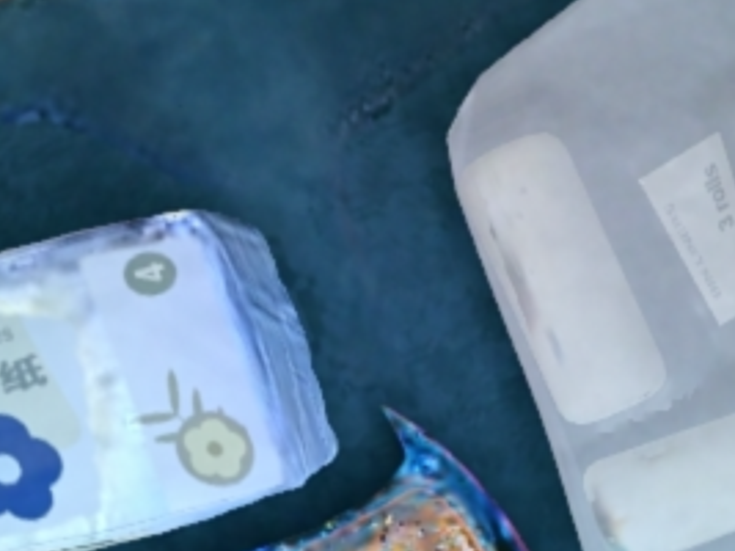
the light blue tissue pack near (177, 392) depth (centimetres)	127
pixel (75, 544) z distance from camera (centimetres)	127
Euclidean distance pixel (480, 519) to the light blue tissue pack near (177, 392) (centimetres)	13
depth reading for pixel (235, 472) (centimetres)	127
